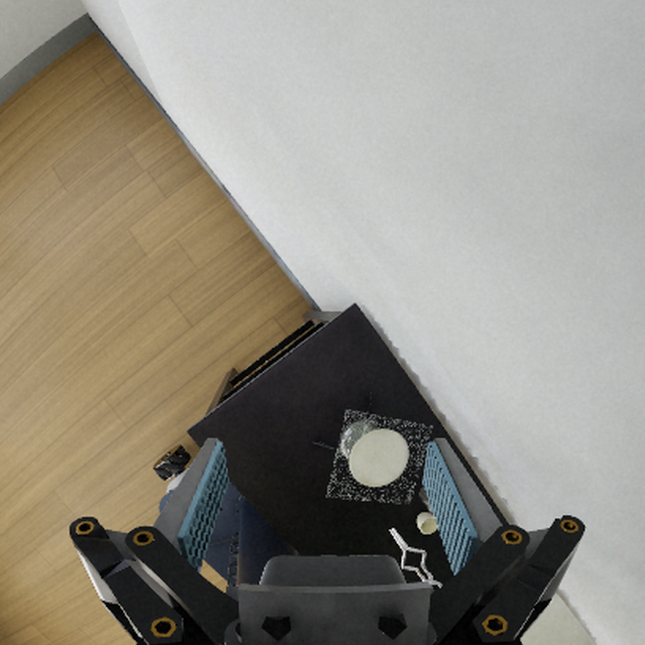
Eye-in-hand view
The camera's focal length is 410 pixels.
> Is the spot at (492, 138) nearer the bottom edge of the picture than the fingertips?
No.
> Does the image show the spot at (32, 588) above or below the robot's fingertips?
Below.
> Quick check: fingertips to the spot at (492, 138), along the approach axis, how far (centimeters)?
~6.1 cm.
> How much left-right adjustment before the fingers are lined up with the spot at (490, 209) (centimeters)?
11.0 cm to the right.
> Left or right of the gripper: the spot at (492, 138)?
Right.
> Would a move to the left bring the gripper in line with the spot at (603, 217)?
No.
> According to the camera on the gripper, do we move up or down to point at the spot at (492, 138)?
Up.
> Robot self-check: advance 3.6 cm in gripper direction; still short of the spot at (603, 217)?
No.
